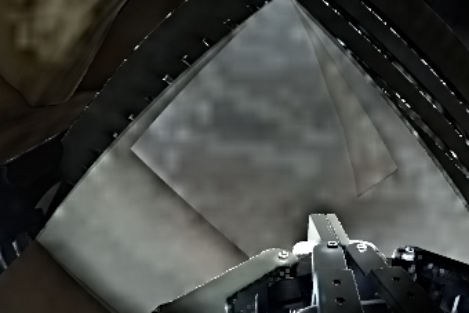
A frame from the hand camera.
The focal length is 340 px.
Prompt: left or right to line up w/ point column 119, row 240?
Response: Left

Prompt: What is the forward (approach-axis) distance from the jaw tips to point column 7, row 127? A rough figure will do.
Response: 0.18 m

Prompt: Along the gripper's pointing direction, would point column 155, row 290 lie beyond a 0.03 m advance? (Y/N)
Response: N

Prompt: Which direction and how far sideways to align the fingertips with point column 155, row 290? A rough figure will do.
Response: Left by 0.10 m

